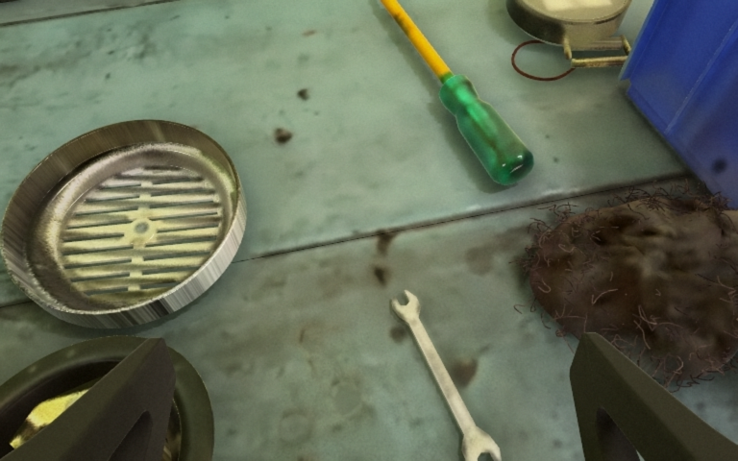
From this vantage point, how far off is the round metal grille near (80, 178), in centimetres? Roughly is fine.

31 centimetres

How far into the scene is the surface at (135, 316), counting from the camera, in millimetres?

254 millimetres

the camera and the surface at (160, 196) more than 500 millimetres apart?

no

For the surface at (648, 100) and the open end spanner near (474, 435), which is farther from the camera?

the surface at (648, 100)

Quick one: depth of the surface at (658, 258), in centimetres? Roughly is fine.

25 centimetres

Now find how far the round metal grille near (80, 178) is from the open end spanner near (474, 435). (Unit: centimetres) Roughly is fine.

25 centimetres

